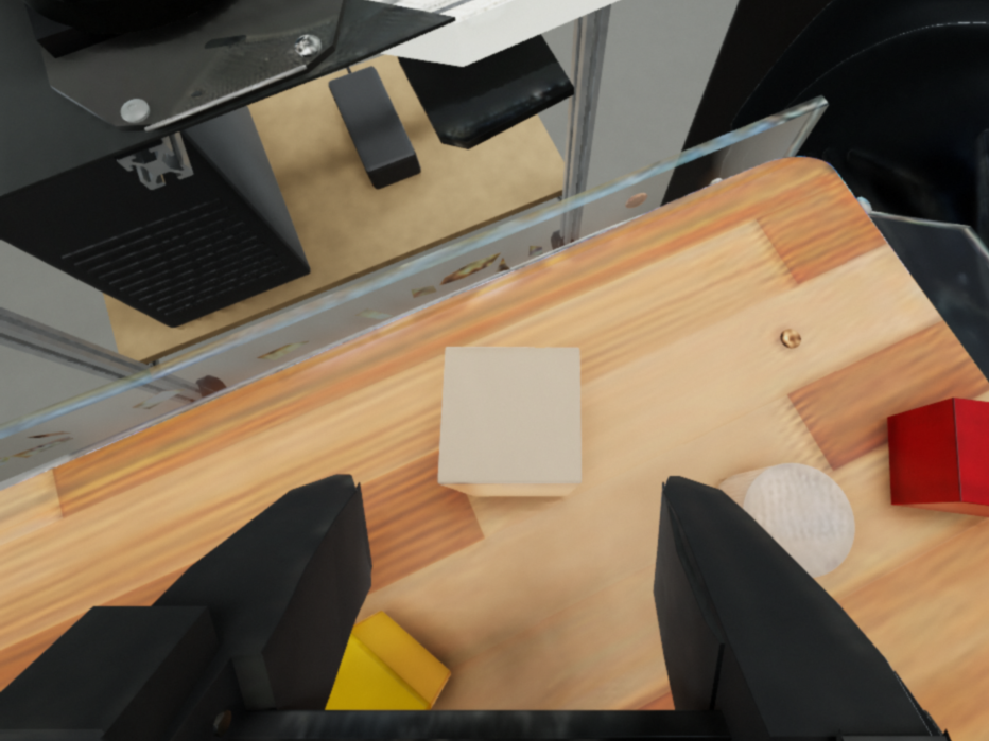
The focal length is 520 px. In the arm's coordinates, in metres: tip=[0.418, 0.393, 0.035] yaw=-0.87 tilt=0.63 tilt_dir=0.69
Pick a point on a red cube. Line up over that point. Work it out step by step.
Red cube: pixel (986, 472)
Spot straight below the gripper: (523, 524)
Offset right in the picture ~ 0.125 m
Offset up in the picture ~ 0.013 m
Picture right, in the arm's axes = (cos(yaw), sin(yaw)) = (cos(-0.87), sin(-0.87)) = (0.645, -0.764)
Picture up, in the arm's axes = (-sin(yaw), cos(yaw)) = (0.764, 0.645)
Move = offset right * picture right + offset up * picture up = 0.125 * (0.645, -0.764) + 0.013 * (0.764, 0.645) = (0.091, -0.087) m
New position = tip + move = (0.418, 0.393) + (0.091, -0.087) = (0.509, 0.306) m
Length of the move = sqrt(0.091**2 + (-0.087)**2) = 0.126 m
Lined up before moving (within 0.02 m)? 0.126 >= 0.02, so no
